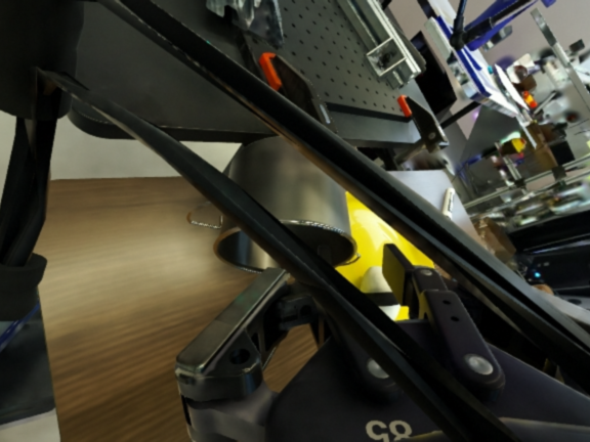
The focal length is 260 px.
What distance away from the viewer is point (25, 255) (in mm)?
78

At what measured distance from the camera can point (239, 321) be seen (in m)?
0.087

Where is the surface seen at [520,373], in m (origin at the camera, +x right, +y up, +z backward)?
(0.062, -0.042, -0.069)

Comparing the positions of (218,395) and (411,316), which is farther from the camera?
(411,316)

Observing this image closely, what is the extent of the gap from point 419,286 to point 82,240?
186 millimetres

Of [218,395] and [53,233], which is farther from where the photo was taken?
[53,233]

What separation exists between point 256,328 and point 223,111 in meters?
0.183

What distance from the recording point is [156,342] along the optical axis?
16.0 centimetres

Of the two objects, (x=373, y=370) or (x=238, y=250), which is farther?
(x=238, y=250)

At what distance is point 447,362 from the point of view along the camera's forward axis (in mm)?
70

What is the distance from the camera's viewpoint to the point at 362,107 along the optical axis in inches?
13.26

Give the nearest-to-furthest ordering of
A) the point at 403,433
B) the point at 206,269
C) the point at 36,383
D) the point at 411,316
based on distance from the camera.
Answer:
the point at 403,433
the point at 411,316
the point at 206,269
the point at 36,383

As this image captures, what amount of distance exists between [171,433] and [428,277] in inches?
6.35

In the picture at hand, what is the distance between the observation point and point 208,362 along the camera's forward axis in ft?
0.239

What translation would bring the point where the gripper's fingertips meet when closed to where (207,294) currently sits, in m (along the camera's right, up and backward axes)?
(-0.100, -0.028, -0.019)

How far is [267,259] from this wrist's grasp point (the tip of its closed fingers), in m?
0.082

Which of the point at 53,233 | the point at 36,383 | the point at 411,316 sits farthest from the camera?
the point at 36,383

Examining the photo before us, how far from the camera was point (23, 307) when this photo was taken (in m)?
0.079

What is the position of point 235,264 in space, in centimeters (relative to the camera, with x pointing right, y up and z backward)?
(-4.4, -3.3, -20.0)

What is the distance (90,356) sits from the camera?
143mm

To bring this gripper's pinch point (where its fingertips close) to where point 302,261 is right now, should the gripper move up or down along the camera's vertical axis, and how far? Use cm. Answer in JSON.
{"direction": "up", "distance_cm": 2.0}

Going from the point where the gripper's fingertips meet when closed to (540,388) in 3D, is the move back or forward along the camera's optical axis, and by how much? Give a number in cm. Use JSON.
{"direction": "back", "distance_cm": 10.3}

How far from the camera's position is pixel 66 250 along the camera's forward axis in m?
0.154

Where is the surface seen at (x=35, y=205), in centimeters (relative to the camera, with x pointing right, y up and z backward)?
(-7.2, 0.4, -7.6)

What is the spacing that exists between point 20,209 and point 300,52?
308mm

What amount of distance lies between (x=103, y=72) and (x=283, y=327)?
7.64 inches

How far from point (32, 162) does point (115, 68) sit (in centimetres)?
14.7
